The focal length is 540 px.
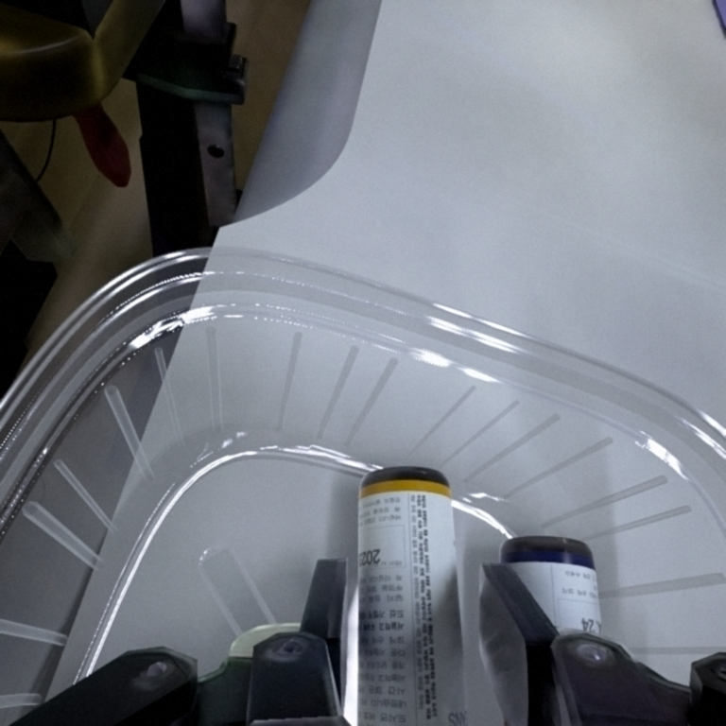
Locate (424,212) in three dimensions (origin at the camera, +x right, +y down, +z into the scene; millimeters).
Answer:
(24, -59, 210)

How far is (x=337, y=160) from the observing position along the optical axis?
210mm

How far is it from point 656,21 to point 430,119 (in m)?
0.219

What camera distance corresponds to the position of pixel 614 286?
22.0 centimetres

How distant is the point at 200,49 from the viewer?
0.260 m

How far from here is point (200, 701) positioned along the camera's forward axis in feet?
0.253

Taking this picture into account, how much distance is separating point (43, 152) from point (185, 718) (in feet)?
3.989

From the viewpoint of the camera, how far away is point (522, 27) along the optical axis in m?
0.294

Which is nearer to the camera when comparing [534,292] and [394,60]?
[534,292]

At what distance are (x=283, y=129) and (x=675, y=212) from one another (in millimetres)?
186

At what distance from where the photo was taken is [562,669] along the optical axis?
0.076 m

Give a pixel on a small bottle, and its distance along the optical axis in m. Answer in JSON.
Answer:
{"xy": [413, 613], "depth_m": 0.117}

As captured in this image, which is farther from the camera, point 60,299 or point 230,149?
point 60,299

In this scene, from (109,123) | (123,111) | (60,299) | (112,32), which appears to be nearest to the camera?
(112,32)

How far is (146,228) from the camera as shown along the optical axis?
3.343 ft

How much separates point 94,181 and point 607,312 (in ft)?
3.542

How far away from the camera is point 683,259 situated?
9.45 inches

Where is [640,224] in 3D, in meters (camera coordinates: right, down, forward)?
(0.126, -0.063, 0.243)
